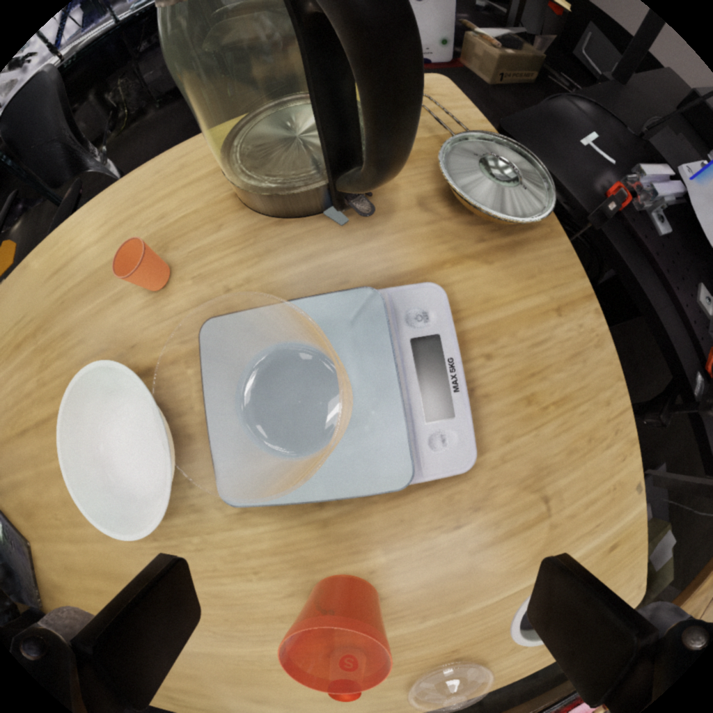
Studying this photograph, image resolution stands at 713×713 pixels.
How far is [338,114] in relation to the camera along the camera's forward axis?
0.528 feet

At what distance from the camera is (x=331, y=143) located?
0.597 ft

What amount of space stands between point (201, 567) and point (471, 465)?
0.850 feet

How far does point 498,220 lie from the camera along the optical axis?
244mm

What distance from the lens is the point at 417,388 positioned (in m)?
0.224

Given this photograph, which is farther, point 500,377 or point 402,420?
point 500,377

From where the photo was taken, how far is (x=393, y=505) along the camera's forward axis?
0.228 metres

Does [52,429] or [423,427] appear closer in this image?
[423,427]

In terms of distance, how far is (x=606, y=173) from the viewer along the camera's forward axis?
0.874ft

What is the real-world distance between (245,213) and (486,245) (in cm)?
23.1

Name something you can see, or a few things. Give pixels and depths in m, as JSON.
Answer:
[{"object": "white bowl", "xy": [110, 413], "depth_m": 0.243}, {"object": "clear lid", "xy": [458, 691], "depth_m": 0.170}, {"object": "orange cup", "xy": [358, 657], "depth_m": 0.164}, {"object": "metal pot lid", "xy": [531, 198], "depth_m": 0.233}, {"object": "black chair", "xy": [55, 167], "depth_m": 0.530}, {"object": "clear cup", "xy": [254, 395], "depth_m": 0.212}]

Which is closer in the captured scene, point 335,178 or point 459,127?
point 335,178

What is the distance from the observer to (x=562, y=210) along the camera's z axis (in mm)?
306

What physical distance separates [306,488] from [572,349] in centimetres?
25.3

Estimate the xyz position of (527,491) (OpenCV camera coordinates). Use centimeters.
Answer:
(14.5, 11.5, 22.2)

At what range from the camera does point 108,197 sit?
0.971 feet

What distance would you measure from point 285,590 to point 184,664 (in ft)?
0.697

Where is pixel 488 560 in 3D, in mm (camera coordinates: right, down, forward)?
(114, 176, 214)
